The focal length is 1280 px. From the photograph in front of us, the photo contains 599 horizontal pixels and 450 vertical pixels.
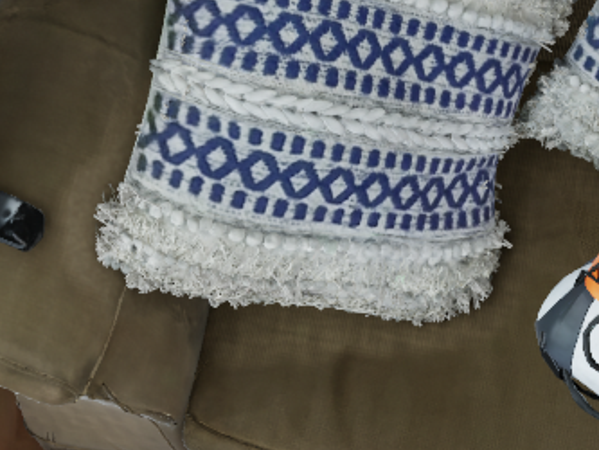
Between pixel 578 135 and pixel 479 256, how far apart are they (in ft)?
0.60

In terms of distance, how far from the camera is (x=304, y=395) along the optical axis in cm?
144.3

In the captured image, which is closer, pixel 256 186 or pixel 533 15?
pixel 256 186

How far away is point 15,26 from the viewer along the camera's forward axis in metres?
1.37

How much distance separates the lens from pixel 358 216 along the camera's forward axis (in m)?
1.32

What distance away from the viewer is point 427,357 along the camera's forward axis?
1.45 meters

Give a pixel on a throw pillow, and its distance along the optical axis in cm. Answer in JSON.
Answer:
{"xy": [292, 150], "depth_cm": 127.3}

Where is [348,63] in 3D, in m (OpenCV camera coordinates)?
(0.049, -0.161, 1.274)

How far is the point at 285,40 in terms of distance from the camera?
4.068ft

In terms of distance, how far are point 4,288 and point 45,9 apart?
31.8 cm

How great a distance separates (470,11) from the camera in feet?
4.33

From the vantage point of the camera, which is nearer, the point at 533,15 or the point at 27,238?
the point at 27,238

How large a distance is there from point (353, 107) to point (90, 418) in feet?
1.72

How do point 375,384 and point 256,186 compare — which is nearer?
point 256,186

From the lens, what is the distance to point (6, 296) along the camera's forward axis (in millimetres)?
1242

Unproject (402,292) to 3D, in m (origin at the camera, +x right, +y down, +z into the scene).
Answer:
(0.111, 0.072, 1.389)

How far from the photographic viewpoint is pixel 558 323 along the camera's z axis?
1.08 m

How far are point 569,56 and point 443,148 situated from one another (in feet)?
0.66
